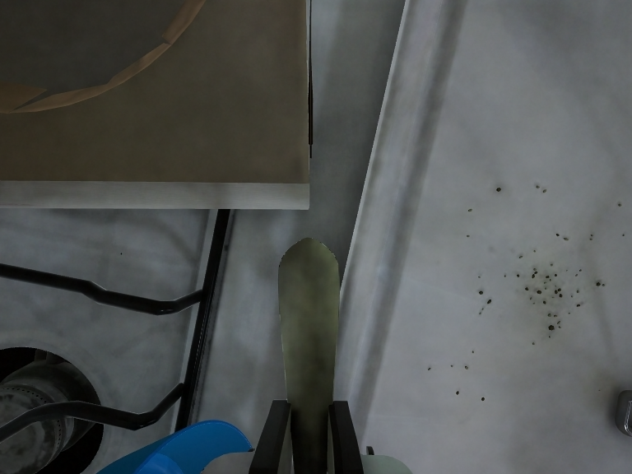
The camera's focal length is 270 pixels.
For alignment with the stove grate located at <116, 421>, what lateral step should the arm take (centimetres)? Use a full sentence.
Lining my fingers up with the stove grate located at <116, 421> takes a sideways move of 9.3 cm to the left.
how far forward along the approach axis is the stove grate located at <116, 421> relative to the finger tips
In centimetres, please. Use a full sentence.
Moving straight along its axis, the tool tip reaches the level of the stove grate located at <116, 421> after 3.3 cm.
